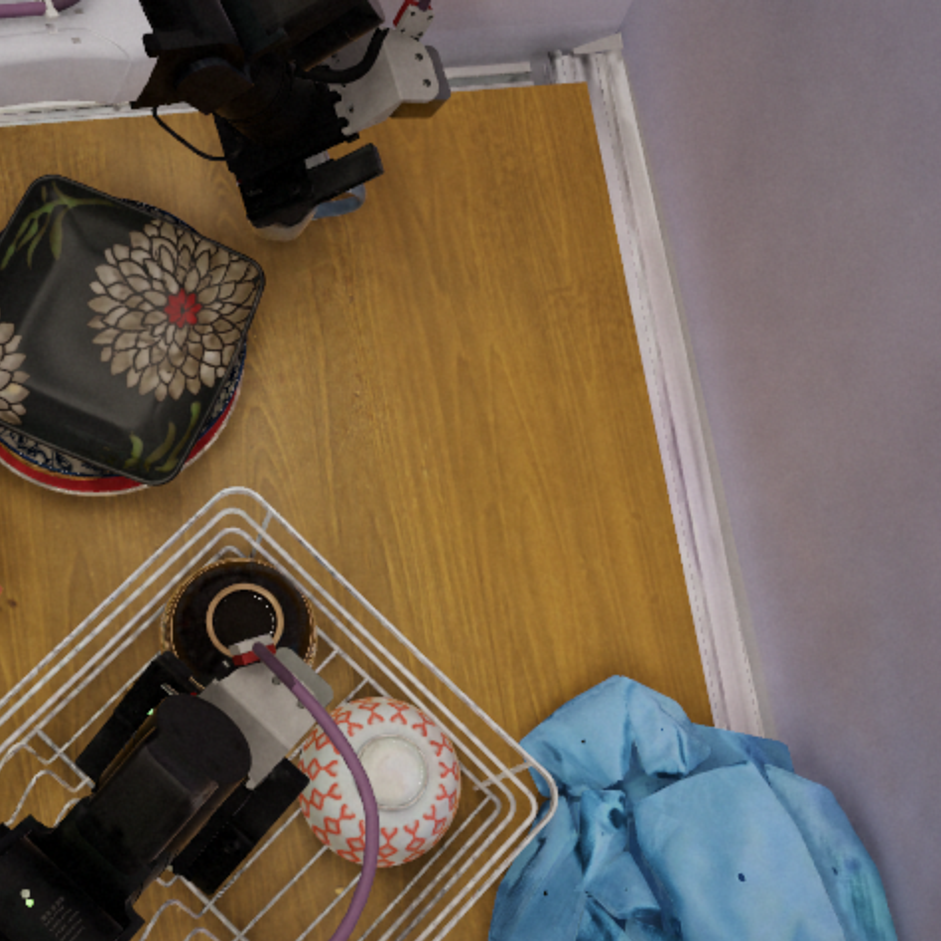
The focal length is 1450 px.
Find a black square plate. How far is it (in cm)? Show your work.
Location: (167, 312)
Edges: (47, 446), (154, 214)
Size in the image = √((154 − 47)² + (446 − 214)²) = 255 px
Real size ≈ 19.4 cm
Distance from the camera = focal length × real size / size in the image = 1450 × 19.4 / 255 = 110.3 cm
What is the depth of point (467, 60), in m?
1.27
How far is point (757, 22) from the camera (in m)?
0.99
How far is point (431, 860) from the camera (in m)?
1.01
